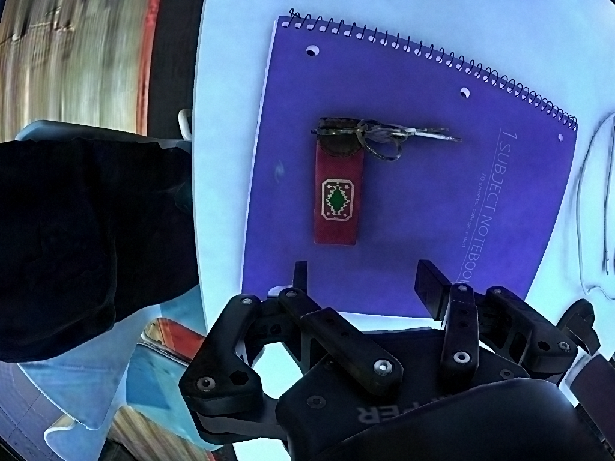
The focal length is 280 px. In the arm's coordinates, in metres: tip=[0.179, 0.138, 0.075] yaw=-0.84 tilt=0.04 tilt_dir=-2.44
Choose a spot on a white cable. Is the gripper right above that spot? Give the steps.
White cable: pixel (593, 140)
Spot straight below the gripper: (355, 252)
Offset right in the picture ≈ 0.254 m
Offset up in the picture ≈ 0.111 m
Picture right, in the arm's axes = (cos(yaw), sin(yaw)) = (cos(-0.84), sin(-0.84)) = (0.667, -0.745)
Picture up, in the arm's axes = (-sin(yaw), cos(yaw)) = (0.745, 0.667)
Move = offset right × picture right + offset up × picture up = 0.254 × (0.667, -0.745) + 0.111 × (0.745, 0.667) = (0.252, -0.115) m
New position = tip + move = (0.179, 0.138) + (0.252, -0.115) = (0.431, 0.023) m
Length of the move = √(0.252² + (-0.115)²) = 0.277 m
Lined up (within 0.02 m)? 0.277 ≥ 0.02, so no
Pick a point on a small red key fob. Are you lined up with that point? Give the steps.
Small red key fob: pixel (338, 152)
Spot straight below the gripper: (355, 252)
Offset right in the picture ≈ -0.016 m
Offset up in the picture ≈ 0.071 m
Picture right, in the arm's axes = (cos(yaw), sin(yaw)) = (cos(-0.84), sin(-0.84)) = (0.667, -0.745)
Picture up, in the arm's axes = (-sin(yaw), cos(yaw)) = (0.745, 0.667)
Move = offset right × picture right + offset up × picture up = -0.016 × (0.667, -0.745) + 0.071 × (0.745, 0.667) = (0.042, 0.059) m
New position = tip + move = (0.179, 0.138) + (0.042, 0.059) = (0.221, 0.197) m
Length of the move = √(0.042² + 0.059²) = 0.072 m
Lined up (within 0.02 m)? 0.072 ≥ 0.02, so no
